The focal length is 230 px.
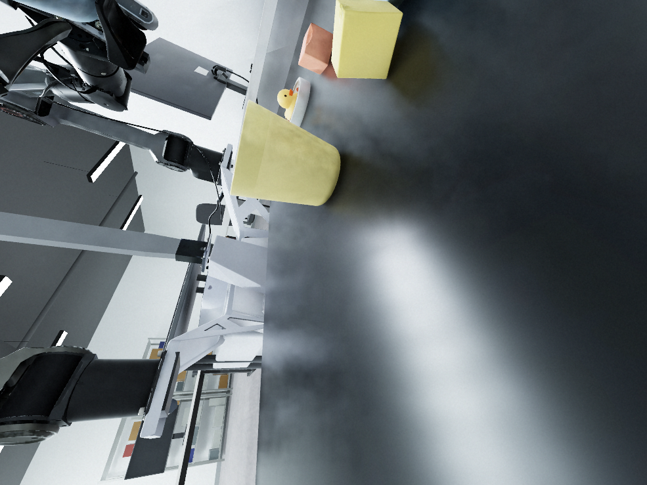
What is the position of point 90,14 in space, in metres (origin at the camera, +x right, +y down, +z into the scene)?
(-0.238, -0.233, 0.232)

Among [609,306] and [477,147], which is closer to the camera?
[609,306]

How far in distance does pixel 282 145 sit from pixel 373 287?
11.9cm

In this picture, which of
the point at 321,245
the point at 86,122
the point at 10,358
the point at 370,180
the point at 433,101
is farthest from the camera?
the point at 86,122

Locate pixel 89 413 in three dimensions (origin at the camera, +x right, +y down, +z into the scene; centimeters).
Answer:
(-29.3, 21.3, 29.2)

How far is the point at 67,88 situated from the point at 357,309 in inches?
23.41

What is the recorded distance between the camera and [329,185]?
0.194 m

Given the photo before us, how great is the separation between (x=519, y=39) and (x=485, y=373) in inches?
4.47

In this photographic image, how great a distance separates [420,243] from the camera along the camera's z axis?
0.104m

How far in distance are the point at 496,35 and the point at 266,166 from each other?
0.136 metres

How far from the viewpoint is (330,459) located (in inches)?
5.46

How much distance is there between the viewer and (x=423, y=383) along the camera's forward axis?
0.296 ft

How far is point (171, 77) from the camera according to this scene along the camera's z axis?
81.3 cm

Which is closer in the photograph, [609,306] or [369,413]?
[609,306]

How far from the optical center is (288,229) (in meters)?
0.335

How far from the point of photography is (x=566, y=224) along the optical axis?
0.197 feet

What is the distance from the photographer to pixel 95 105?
1228 millimetres
